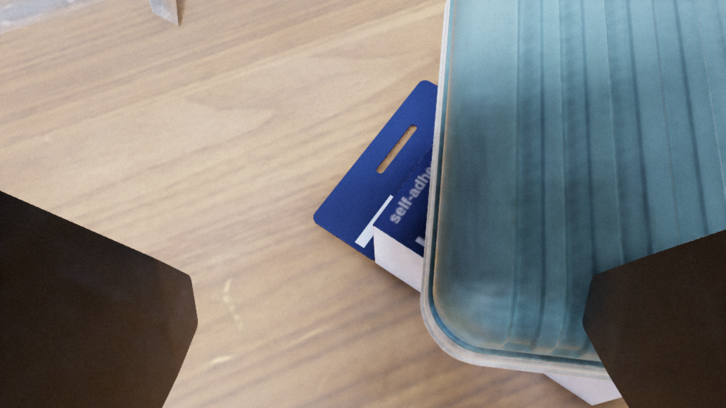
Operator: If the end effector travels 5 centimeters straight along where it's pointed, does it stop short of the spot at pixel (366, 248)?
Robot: yes
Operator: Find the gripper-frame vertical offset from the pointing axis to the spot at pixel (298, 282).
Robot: 5.3 centimeters down
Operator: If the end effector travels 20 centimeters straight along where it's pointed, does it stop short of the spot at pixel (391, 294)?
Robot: no
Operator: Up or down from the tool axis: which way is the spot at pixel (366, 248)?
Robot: down
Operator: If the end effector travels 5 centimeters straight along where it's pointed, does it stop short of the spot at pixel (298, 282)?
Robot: yes
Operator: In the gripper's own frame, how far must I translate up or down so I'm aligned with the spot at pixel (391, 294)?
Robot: 5.4 centimeters down
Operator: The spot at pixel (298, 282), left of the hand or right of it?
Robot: left
